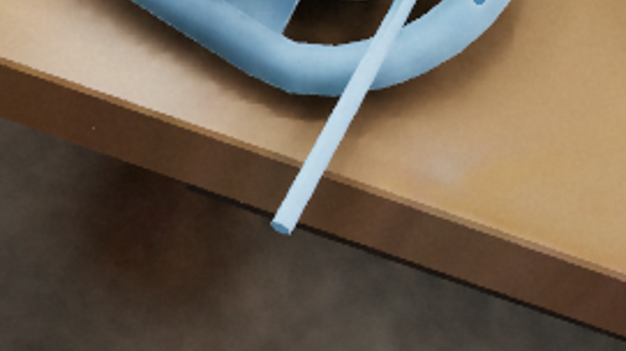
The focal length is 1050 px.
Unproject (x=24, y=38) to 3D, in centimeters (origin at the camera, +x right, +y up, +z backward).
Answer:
(-5.9, 2.8, -20.9)

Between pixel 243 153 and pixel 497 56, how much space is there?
62 millimetres

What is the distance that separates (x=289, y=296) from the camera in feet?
3.381

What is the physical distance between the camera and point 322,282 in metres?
1.046

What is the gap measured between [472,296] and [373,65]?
89.1 centimetres

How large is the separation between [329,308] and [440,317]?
0.112m

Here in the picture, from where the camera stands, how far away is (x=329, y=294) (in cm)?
104.1

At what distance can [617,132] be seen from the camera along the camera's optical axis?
9.07 inches

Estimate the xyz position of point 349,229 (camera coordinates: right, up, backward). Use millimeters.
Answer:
(8, -12, -225)

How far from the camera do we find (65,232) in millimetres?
1009

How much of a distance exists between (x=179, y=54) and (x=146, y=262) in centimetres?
81.6

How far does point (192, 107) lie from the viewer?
0.689ft

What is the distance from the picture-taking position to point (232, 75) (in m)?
0.216

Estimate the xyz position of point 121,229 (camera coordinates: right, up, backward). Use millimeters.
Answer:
(-189, -54, -1024)

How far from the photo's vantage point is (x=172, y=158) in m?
0.219

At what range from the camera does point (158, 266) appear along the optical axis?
3.326 ft
